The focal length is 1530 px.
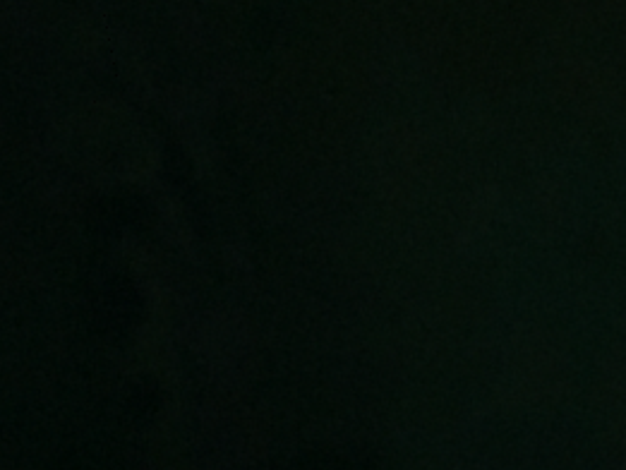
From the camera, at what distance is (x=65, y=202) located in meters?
0.197

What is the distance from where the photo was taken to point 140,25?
0.200 m

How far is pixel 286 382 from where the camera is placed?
0.204 meters

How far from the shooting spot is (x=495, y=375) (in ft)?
0.693

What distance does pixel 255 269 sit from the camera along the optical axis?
203mm

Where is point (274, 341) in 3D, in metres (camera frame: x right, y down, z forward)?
(-0.005, 0.014, 0.203)

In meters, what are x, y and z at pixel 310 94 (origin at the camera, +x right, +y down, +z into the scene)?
(0.000, -0.019, 0.206)

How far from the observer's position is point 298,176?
20.5cm

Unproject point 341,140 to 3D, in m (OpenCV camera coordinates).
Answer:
(0.004, -0.013, 0.207)

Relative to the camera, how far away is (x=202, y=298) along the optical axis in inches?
7.91

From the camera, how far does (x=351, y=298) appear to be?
0.206 meters

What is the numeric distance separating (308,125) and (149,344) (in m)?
0.036

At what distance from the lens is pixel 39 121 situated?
19.6 centimetres
